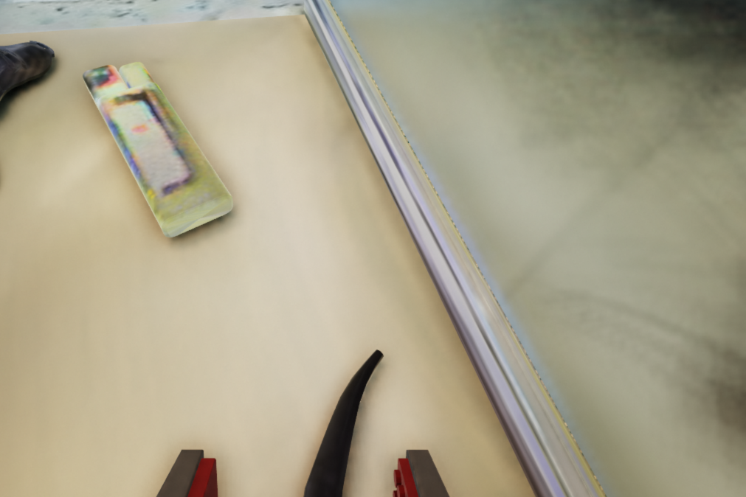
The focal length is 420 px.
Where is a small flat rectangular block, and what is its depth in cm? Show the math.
Pixel: (130, 101)
Opposite edges: (124, 158), (185, 126)
Apparent span = √((185 - 124)² + (158 - 126)²) = 69 px
Physical span ≈ 2.5 cm
Distance from the camera = focal length × physical span / apparent span = 420 × 2.5 / 69 = 15.2 cm
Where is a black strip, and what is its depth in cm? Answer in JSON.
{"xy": [322, 493], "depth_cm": 10.0}
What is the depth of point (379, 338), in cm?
13.1
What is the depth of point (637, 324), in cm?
7.8
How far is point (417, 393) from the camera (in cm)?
12.2
